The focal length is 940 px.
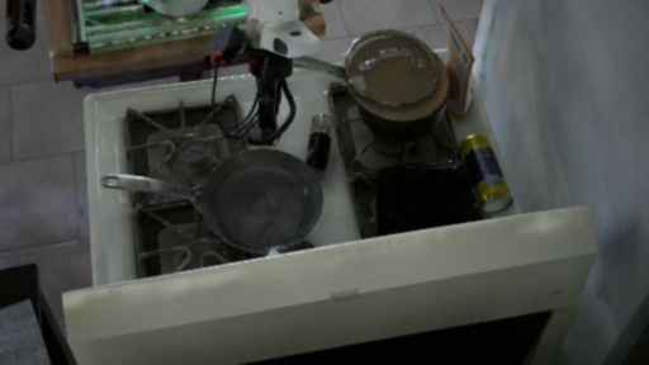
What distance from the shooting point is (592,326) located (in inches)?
62.45

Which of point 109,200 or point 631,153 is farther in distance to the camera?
point 109,200

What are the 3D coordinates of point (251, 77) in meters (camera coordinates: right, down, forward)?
(-0.141, -0.203, 1.825)

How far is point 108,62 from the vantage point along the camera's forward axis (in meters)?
2.103

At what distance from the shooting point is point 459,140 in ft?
5.806

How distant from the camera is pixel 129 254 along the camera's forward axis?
161.7cm

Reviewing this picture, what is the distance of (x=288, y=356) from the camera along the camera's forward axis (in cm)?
141.3

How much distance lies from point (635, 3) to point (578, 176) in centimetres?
36.6

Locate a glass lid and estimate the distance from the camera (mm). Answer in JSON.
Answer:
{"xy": [370, 62], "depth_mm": 1658}

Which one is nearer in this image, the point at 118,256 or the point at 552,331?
the point at 552,331

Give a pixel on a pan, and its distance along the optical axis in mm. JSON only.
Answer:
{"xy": [251, 207], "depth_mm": 1625}

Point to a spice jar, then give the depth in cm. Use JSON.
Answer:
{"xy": [322, 140], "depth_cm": 170.9}

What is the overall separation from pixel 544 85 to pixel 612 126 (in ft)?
0.875

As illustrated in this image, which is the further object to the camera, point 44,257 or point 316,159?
point 44,257

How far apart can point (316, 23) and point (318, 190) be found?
2.288 feet

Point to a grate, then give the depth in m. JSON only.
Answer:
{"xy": [198, 221], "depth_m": 1.613}

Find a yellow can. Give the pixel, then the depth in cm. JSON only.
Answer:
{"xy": [491, 189], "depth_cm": 163.0}

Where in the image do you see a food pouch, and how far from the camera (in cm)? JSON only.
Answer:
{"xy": [460, 61], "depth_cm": 168.8}

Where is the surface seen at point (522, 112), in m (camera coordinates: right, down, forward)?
(0.374, -0.133, 1.773)

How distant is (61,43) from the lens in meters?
2.132

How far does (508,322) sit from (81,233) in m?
1.575

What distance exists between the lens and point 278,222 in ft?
5.277

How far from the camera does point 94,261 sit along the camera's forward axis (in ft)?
5.214
